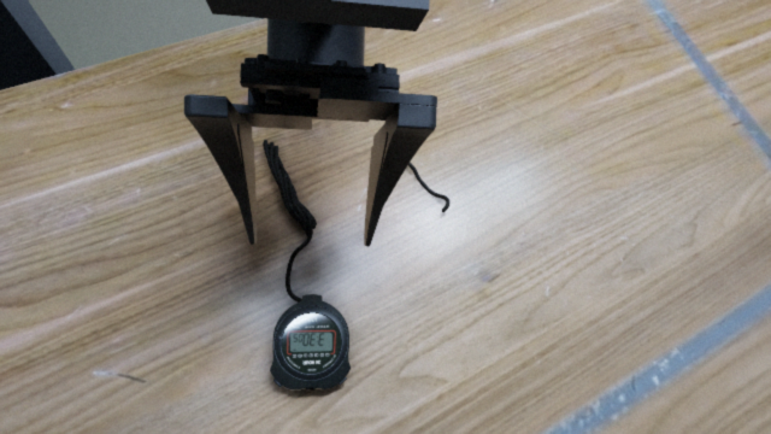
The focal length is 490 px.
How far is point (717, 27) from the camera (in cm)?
58.9
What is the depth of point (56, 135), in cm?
41.6
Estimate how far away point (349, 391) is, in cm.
37.8
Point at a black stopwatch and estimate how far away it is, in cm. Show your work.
Pixel: (300, 364)
Edges: (310, 294), (310, 389)
Size in pixels = 389 - 294 = 95 px
True size: about 7.1 cm
Distance = focal length * true size / size in pixels = 490 * 7.1 / 95 = 36.6 cm
